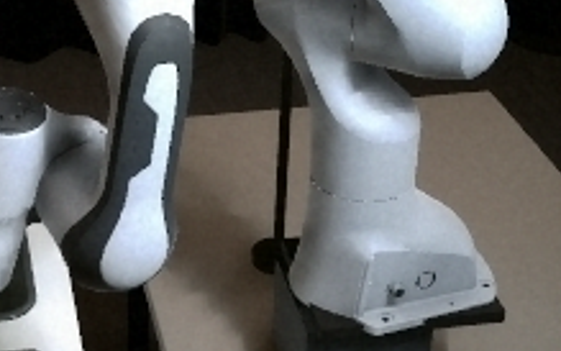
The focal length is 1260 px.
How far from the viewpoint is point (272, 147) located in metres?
1.92

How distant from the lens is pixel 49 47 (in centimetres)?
309.8

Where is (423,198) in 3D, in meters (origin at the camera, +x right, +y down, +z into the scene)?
(0.153, 0.024, 1.388)

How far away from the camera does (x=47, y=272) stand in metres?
1.42

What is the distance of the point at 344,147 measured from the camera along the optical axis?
4.209 feet

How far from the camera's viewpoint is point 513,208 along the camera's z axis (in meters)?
1.81

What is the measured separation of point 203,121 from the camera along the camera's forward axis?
1.98 m

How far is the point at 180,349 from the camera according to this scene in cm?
150.6

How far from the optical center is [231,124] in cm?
197.5

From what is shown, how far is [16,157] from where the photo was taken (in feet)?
3.40

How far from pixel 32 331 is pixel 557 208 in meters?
0.81

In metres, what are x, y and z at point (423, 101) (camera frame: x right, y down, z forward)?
(0.229, -0.120, 2.067)

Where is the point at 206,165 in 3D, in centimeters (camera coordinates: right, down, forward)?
(-11.0, -1.5, 186.6)
